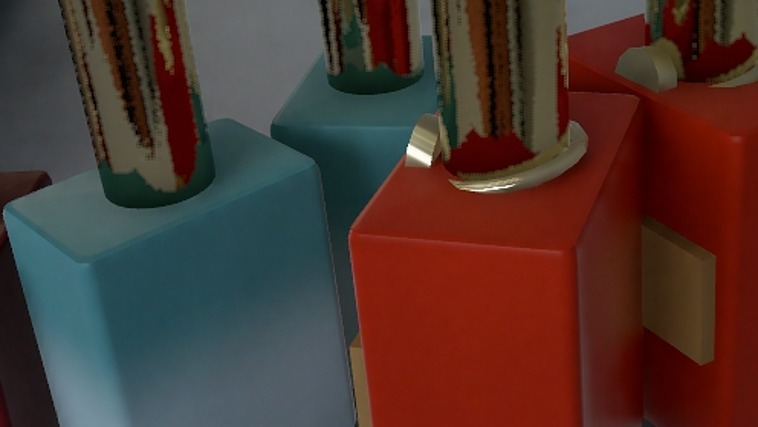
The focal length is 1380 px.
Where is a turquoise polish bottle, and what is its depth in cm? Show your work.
Location: (178, 407)
Edges: (42, 362), (336, 283)
Apparent size = √((336 - 42)² + (362 - 283)²) = 304 px
True size ≈ 3.5 cm
Distance = focal length × true size / apparent size = 1380 × 3.5 / 304 = 15.9 cm
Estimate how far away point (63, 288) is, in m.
0.148
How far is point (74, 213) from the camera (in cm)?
15.1
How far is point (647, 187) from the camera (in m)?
0.158
